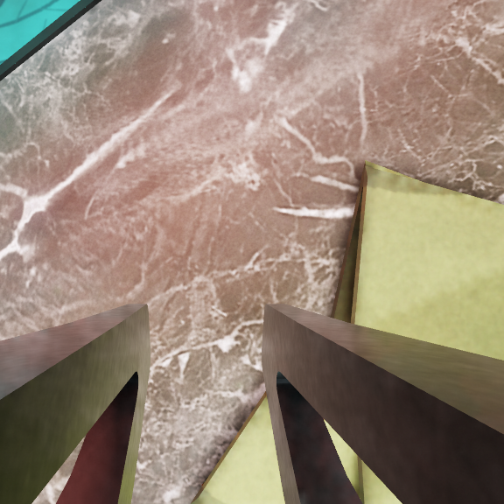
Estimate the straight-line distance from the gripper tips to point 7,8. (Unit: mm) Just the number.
227
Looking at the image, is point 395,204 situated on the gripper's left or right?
right
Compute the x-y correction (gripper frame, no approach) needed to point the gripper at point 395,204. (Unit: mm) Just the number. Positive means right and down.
[83, -11]
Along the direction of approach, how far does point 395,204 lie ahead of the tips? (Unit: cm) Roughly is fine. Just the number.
8
